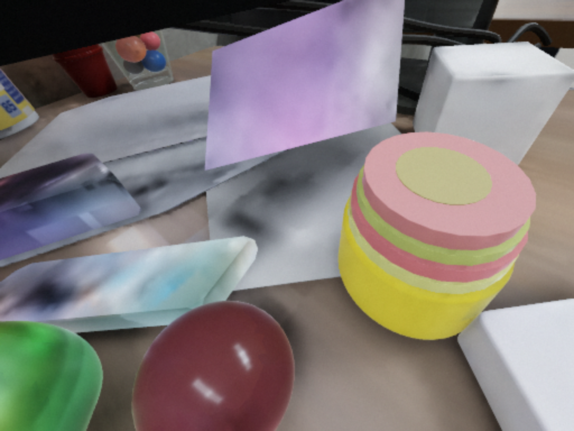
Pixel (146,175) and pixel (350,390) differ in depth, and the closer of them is pixel (350,390).
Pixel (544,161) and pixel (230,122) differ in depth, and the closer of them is pixel (230,122).
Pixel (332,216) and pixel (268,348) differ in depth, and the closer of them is pixel (268,348).
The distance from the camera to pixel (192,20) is 4.2 in.
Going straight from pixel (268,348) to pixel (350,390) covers 2.1 in.
